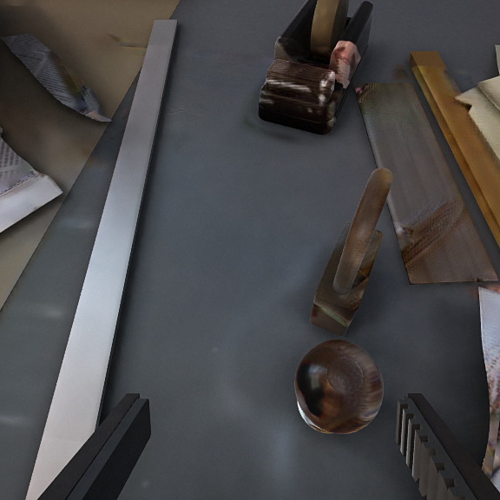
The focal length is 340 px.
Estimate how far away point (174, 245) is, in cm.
23.0
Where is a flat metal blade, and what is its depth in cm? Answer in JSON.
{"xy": [418, 164], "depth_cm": 26.9}
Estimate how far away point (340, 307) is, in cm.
16.7
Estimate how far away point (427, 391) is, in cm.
18.2
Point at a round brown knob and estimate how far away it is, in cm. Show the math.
Location: (337, 392)
Edges: (295, 386), (383, 386)
Size in the image = 383 − 295 = 88 px
True size ≈ 3.5 cm
Distance = focal length × true size ÷ size in the image = 340 × 3.5 ÷ 88 = 13.5 cm
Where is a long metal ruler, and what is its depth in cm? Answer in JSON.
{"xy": [90, 345], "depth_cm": 18.8}
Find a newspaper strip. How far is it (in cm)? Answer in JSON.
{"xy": [64, 89], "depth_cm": 30.8}
